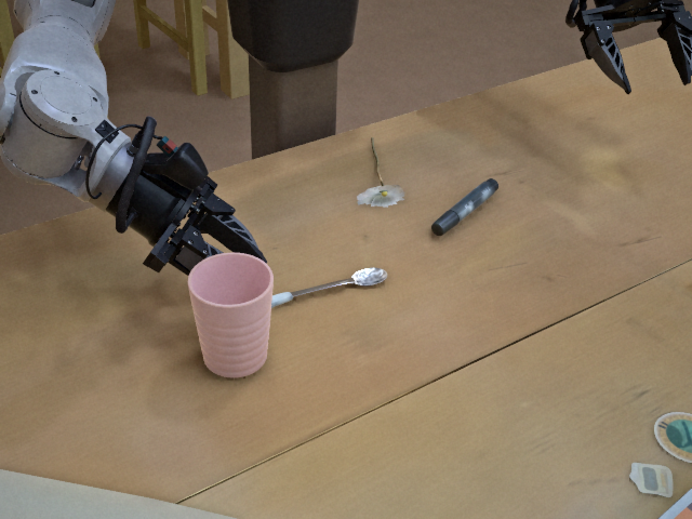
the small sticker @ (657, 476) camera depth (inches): 31.4
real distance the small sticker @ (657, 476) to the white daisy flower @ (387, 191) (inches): 18.9
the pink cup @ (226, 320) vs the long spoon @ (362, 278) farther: long spoon
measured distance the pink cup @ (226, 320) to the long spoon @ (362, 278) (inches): 9.0
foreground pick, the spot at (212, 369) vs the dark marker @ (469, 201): spot at (212, 369)
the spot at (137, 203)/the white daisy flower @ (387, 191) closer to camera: spot at (137, 203)
